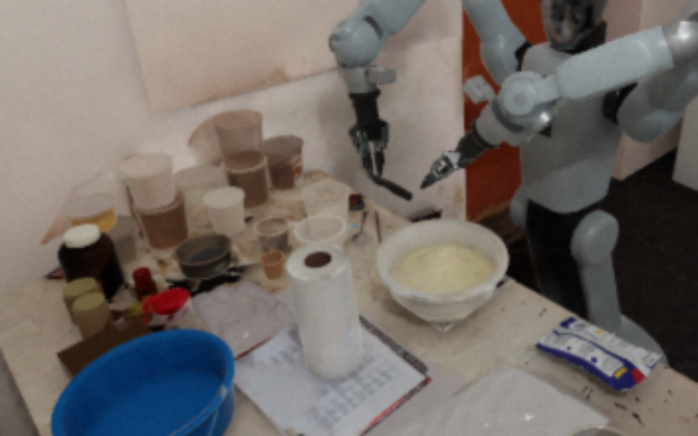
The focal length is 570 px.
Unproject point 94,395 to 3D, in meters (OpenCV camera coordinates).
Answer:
(-0.382, 0.274, 1.091)

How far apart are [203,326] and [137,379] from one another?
0.502ft

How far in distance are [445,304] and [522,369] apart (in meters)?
0.185

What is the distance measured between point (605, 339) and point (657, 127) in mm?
419

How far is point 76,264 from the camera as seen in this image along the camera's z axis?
1.296 meters

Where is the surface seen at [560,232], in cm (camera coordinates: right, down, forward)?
(53.0, 3.5, 133.2)

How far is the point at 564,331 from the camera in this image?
3.513ft

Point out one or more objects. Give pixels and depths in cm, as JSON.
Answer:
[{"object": "printed sheets", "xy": [292, 389], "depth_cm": 106.1}, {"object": "dark grey container", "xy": [207, 256], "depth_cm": 142.5}, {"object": "blue plastic basin", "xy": [145, 423], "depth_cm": 107.0}]

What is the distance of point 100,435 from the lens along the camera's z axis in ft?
3.494

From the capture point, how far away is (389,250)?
1.201 metres

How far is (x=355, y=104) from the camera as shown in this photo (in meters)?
1.212

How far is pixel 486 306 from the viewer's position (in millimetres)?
1189

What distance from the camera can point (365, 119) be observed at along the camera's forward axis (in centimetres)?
121.7

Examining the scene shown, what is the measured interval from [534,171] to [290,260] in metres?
0.636

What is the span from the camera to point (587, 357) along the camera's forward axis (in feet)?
3.197
